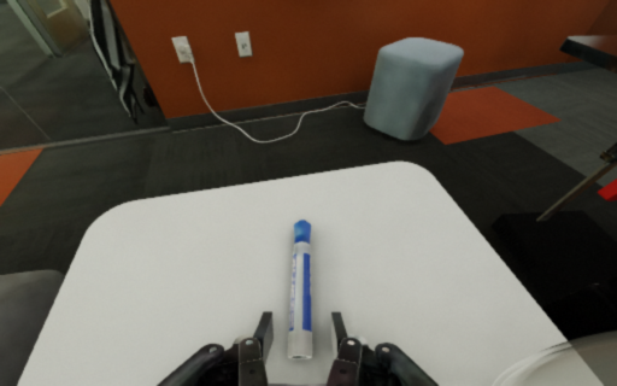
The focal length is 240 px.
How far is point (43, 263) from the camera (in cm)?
90.4
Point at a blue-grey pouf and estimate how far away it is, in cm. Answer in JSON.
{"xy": [417, 74], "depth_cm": 116.6}
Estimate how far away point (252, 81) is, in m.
1.45
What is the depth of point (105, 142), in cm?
143.7
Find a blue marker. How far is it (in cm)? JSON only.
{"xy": [303, 299], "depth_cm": 19.3}
